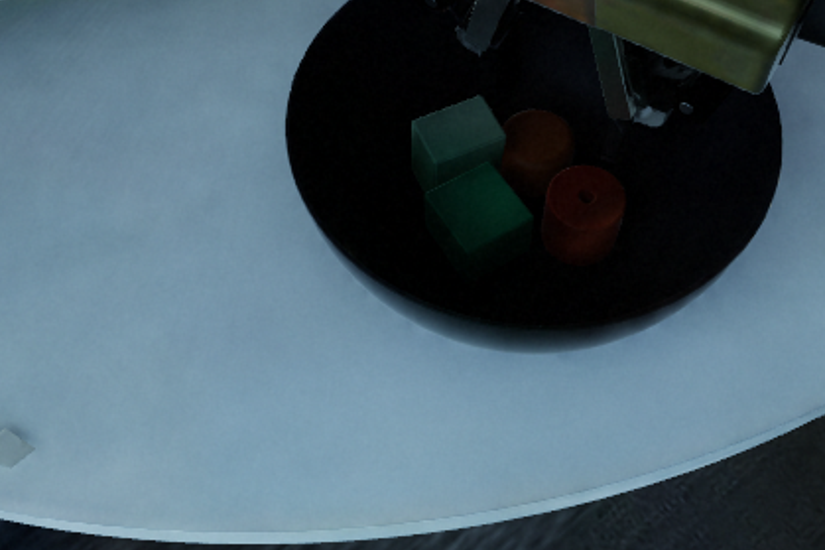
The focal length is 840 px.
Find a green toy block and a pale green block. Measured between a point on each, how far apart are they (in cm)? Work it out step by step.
Green toy block: at (503, 225), depth: about 31.3 cm
Pale green block: at (442, 131), depth: about 32.1 cm
Gap across the image: about 4.3 cm
Depth gap = 32.1 - 31.3 = 0.8 cm
Straight-line distance = sqrt(gap across the image^2 + depth gap^2) = sqrt(4.3^2 + 0.8^2) = 4.4 cm
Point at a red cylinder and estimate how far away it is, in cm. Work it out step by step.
Pixel: (591, 223)
Edge pixels: (570, 263), (594, 167)
Apparent size = sqrt((594 - 570)^2 + (263 - 167)^2) = 99 px
Physical size: about 3.8 cm
Depth = focal length * physical size / apparent size = 840 * 3.8 / 99 = 32.2 cm
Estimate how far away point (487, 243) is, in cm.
30.9
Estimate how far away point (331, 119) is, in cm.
32.8
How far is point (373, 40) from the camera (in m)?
0.339
